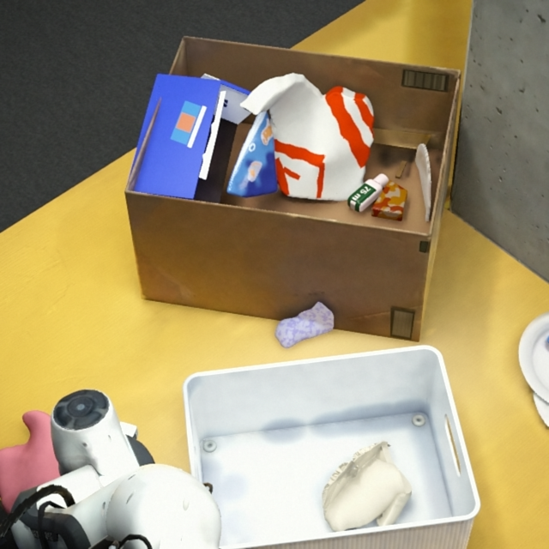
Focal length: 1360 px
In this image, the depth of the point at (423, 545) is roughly 1.86 metres.
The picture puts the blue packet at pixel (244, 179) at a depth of 2.17 metres.
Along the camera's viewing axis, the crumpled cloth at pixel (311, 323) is 2.20 metres out.
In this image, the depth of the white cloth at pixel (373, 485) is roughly 1.96 metres.
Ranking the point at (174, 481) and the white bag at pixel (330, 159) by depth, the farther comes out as the white bag at pixel (330, 159).
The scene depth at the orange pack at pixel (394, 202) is 2.24 metres.
